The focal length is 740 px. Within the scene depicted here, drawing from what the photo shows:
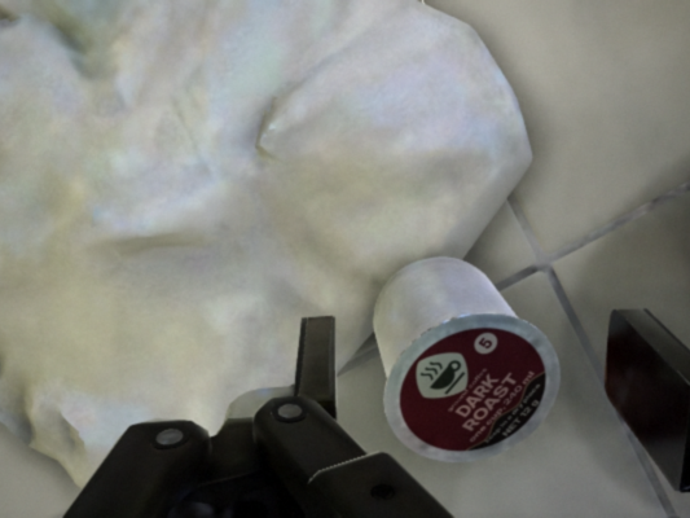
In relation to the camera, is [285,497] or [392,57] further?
[392,57]

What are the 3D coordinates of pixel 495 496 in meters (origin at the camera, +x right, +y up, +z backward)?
(0.053, -0.083, -0.258)

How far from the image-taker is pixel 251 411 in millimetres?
128

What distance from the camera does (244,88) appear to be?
8.80 inches

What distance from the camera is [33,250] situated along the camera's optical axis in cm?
22.3

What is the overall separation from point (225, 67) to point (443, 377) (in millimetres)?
111

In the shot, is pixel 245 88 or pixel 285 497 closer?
pixel 285 497

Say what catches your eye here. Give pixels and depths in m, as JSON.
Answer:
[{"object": "coffee pod", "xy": [457, 393], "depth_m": 0.199}]

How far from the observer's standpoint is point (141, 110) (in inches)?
8.84

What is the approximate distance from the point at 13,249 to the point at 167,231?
49 millimetres

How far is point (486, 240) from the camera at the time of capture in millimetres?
245

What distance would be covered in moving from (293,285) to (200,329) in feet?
0.110

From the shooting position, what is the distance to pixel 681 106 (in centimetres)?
23.9

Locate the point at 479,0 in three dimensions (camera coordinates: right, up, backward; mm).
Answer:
(43, 82, -234)

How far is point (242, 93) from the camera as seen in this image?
224mm

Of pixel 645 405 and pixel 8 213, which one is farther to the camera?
pixel 8 213

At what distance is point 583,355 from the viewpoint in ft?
0.824

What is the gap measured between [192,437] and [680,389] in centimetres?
8.5
